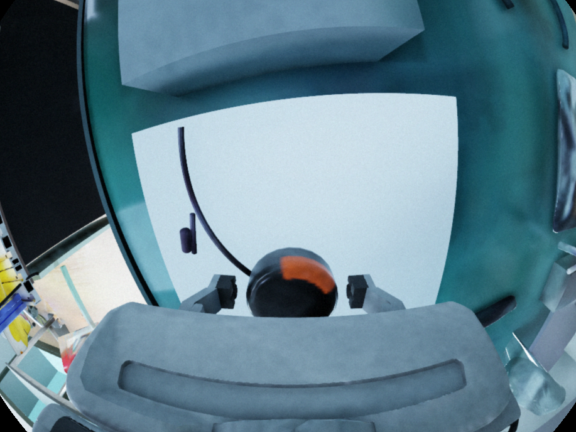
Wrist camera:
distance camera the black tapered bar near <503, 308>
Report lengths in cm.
Somewhere near 18.8 centimetres.

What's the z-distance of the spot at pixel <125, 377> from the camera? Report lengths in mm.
Looks like 66 millimetres.

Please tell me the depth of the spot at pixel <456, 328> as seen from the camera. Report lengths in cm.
It's roughly 8.7 centimetres from the lens.

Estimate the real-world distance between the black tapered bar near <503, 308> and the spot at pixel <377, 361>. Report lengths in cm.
About 25.3 centimetres.

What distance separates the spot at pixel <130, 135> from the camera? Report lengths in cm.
Around 13.6 centimetres.

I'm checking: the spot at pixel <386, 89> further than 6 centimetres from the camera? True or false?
true

